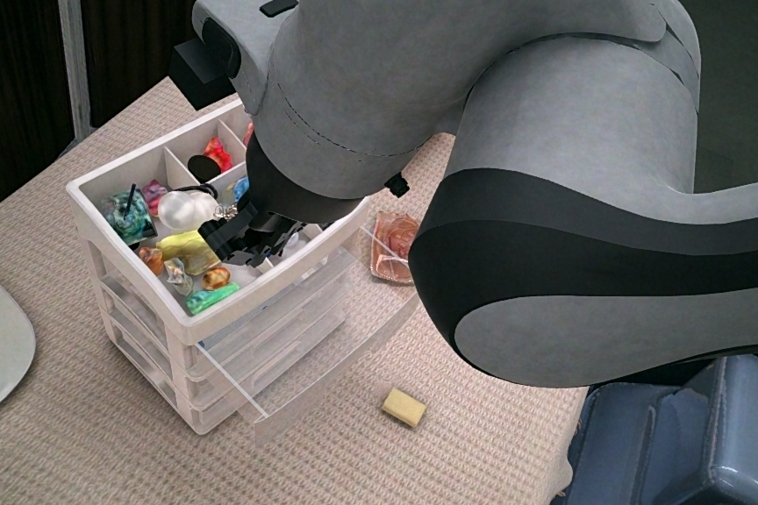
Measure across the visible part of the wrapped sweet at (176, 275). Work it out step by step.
Real size: about 3.2 cm
Opposite edges: (167, 260), (188, 293)
Size in pixels = sqrt((188 - 167)^2 + (293 - 260)^2) = 39 px
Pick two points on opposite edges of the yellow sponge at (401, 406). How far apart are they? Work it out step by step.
Real size: about 4.1 cm
Opposite edges: (386, 397), (420, 417)
Size in pixels = sqrt((420 - 386)^2 + (417 - 397)^2) = 39 px
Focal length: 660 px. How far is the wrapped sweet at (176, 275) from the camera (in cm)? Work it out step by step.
Distance from the camera = focal length * real size / size in pixels = 660 * 3.2 / 39 = 54.2 cm
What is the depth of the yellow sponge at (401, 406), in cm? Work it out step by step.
Distance from the camera = focal length * real size / size in pixels = 660 * 4.1 / 39 = 69.4 cm
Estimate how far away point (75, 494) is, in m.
0.614
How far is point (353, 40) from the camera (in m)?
0.245
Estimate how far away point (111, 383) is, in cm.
68.2
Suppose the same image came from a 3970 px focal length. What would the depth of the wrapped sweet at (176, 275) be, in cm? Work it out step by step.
Distance from the camera = focal length * real size / size in pixels = 3970 * 3.2 / 39 = 325.7 cm
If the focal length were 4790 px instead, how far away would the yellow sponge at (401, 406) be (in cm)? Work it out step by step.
Distance from the camera = focal length * real size / size in pixels = 4790 * 4.1 / 39 = 503.6 cm
